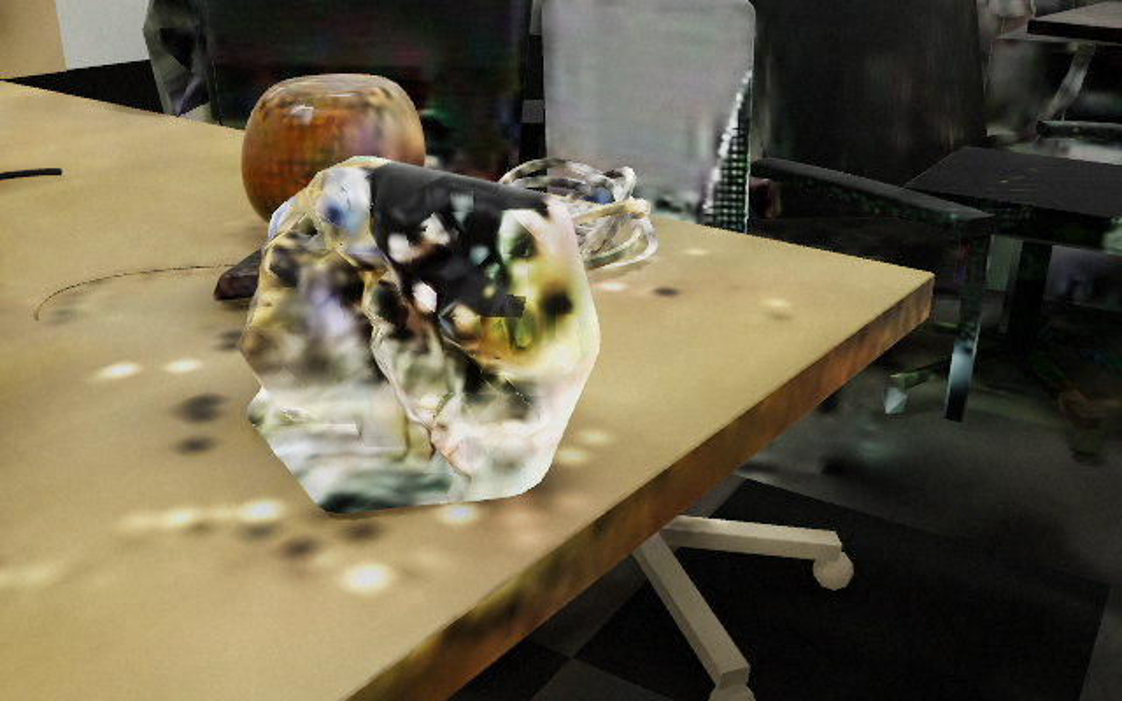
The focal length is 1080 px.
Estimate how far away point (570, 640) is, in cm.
148.6
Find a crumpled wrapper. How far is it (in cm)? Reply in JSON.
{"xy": [449, 309], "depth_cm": 31.8}
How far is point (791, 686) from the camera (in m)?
1.405
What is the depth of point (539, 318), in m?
0.319
